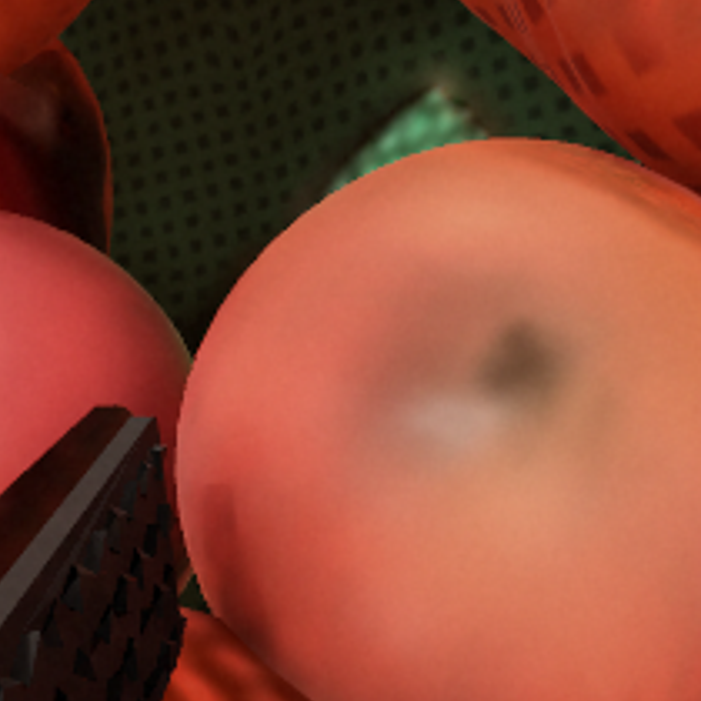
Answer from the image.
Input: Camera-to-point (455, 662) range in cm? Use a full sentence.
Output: The distance between the camera and point (455, 662) comes out to 8 cm.
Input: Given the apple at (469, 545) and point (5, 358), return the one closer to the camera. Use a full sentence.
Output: Checking the apple at (469, 545) against point (5, 358), the one with less depth is the apple at (469, 545).
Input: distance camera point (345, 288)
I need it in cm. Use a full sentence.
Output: Point (345, 288) has a depth from the camera of 9 cm.
